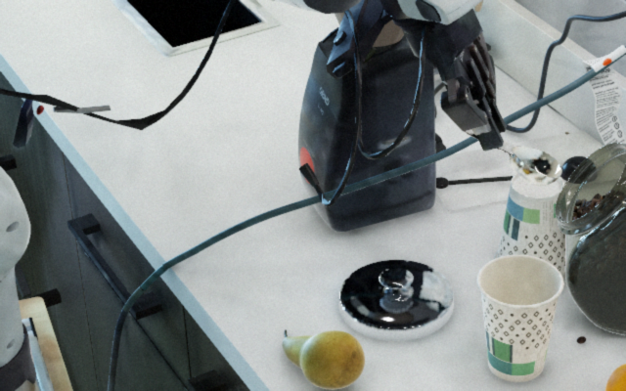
Q: need distance the shiny round lid @ (385,287) to the silver spoon @ (546,171)
A: 0.23 m.
Q: How far is the black coffee scoop @ (441,184) beyond the surface at (533,334) as seen from the camera?
A: 0.34 m.
Q: camera to the pear @ (323,360) longer than camera to the surface at (101,84)? Answer yes or no.
A: No.
Q: Give me the range from the camera to the shiny round lid @ (385,287).
A: 1.80 m.
Q: Find the real distance, not the image one, between the pear @ (323,360) and the black coffee scoop @ (441,184).
A: 0.41 m.
Q: Which one is farther, camera-wise: the silver spoon @ (546,171) or the surface at (89,375)?
A: The surface at (89,375).
